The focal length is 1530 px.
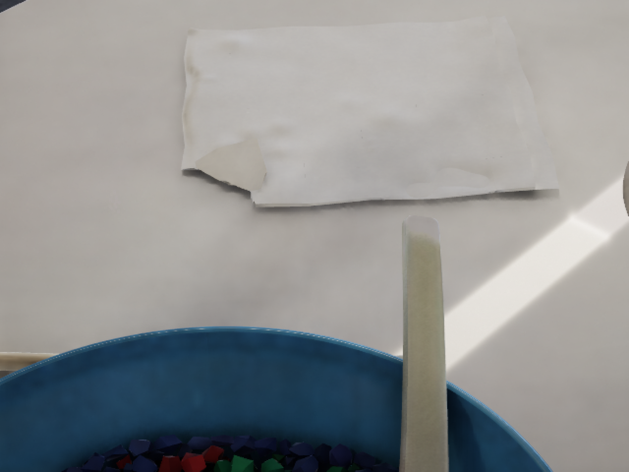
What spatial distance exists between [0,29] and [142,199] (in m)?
0.14

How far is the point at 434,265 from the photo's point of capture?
387 millimetres

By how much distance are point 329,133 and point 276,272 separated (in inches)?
3.25

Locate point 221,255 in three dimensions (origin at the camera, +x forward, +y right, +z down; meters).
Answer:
(0.522, -0.032, 0.007)

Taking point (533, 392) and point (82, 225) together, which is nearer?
point (533, 392)

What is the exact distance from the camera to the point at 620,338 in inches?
18.97

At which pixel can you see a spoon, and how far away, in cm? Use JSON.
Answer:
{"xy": [420, 378], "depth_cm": 37.0}

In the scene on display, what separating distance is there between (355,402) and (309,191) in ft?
0.55

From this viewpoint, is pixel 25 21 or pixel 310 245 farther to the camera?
pixel 25 21

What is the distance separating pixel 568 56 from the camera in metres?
0.61

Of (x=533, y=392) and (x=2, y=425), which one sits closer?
(x=2, y=425)

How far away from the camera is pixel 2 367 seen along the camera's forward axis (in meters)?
0.47

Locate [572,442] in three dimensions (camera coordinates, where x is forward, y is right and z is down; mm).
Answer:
(447, 75, 60)

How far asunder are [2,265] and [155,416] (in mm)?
146

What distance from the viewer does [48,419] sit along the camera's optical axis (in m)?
0.39

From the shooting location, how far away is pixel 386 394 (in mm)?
386

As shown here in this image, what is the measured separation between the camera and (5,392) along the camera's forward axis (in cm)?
38.1

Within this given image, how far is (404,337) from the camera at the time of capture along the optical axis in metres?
0.38

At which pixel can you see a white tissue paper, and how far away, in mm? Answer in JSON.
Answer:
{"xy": [292, 84], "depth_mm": 603}
